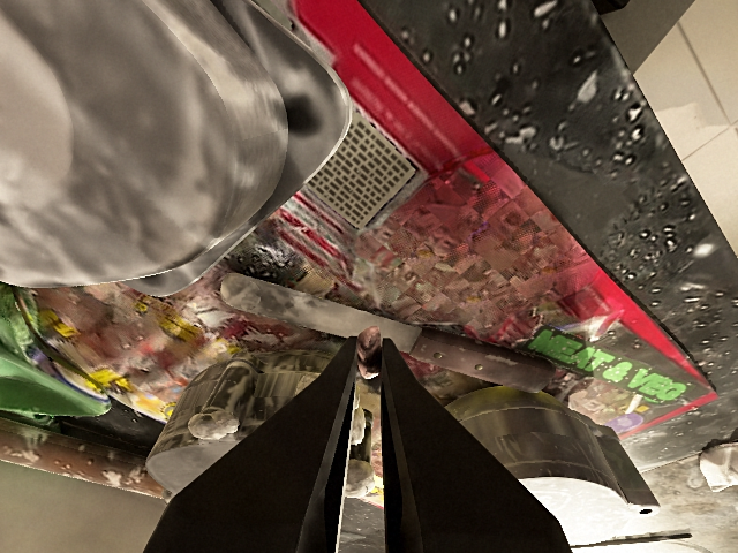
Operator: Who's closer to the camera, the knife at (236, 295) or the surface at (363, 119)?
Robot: The surface at (363, 119) is closer.
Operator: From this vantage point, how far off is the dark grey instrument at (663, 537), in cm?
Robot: It's roughly 32.4 cm from the lens.
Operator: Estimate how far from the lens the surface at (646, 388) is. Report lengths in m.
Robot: Maybe 0.210 m.
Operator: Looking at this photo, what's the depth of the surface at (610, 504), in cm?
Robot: Approximately 17.0 cm.
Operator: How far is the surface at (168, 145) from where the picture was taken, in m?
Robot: It's about 0.066 m away.
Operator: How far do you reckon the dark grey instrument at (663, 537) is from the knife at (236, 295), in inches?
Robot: Around 19.0 in.
